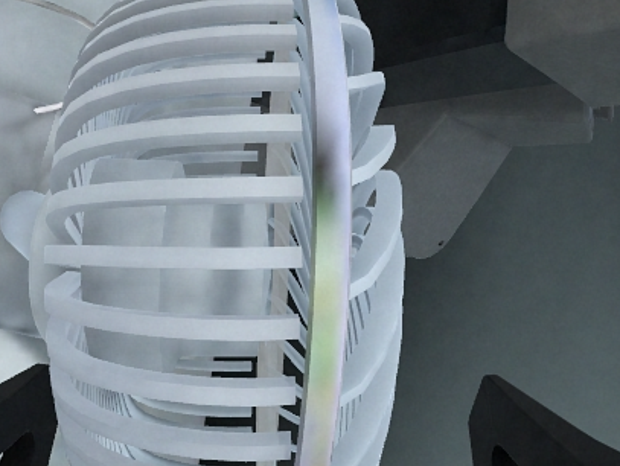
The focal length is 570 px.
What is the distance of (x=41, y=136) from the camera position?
223 mm

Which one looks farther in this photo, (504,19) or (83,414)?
(504,19)

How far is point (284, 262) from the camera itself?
0.080 metres

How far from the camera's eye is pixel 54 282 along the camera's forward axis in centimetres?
10.2

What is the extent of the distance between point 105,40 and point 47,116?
0.145 metres

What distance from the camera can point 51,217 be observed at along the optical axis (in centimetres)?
9.2

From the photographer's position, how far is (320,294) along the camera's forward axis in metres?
0.076

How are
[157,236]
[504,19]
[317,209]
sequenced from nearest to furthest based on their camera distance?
[317,209]
[157,236]
[504,19]

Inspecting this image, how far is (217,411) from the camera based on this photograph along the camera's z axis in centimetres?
20.9

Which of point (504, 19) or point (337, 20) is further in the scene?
point (504, 19)

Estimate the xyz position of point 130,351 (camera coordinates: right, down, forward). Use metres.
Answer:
(-0.043, 0.029, 0.131)

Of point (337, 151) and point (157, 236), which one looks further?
point (157, 236)

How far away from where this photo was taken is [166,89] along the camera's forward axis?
0.088 meters

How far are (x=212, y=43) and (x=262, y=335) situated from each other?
50 millimetres

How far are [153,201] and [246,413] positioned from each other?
0.150 metres

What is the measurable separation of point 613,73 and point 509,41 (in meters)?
0.095

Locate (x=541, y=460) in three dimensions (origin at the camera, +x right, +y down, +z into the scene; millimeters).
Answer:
(38, 37, 82)

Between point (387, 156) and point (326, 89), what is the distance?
0.048ft

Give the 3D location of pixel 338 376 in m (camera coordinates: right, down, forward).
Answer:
(0.004, 0.020, 0.077)

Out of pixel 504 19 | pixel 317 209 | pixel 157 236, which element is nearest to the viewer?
pixel 317 209

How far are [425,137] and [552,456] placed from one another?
2.433ft

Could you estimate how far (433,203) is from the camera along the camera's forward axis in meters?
0.875

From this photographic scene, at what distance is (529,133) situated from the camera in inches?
30.28
